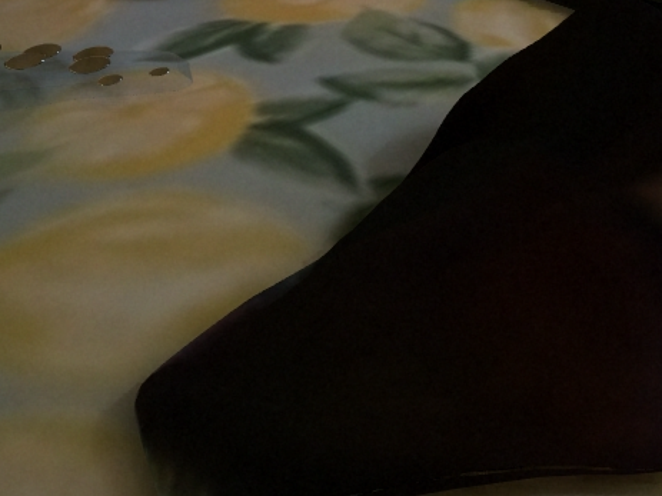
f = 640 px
What's the depth to the spot at pixel <338, 135>? A rough figure will do. Write numbers in words.
=> Twenty centimetres.
Would the spot at pixel <173, 42> be more than 40 centimetres from the camera in this shot? True or false?
=> False.
Quick one: depth of the spot at pixel <219, 170>? A rough figure will do. Write numbers in words.
=> Nineteen centimetres.
The spot at pixel <173, 42> and the spot at pixel <582, 155>: distance? A rough figure will do. Write numbers in words.
=> Nineteen centimetres.
Find which of the spot at pixel <29, 19> and the spot at pixel <0, 429> lies farther from the camera.
=> The spot at pixel <29, 19>.
Has the spot at pixel <463, 177> got more than 20 centimetres of space between it and the camera? True or false?
=> False.
Tell me the distance between the spot at pixel <29, 19> and the spot at pixel <219, 170>. A rough figure will do. Write numbers in words.
=> Fifteen centimetres.
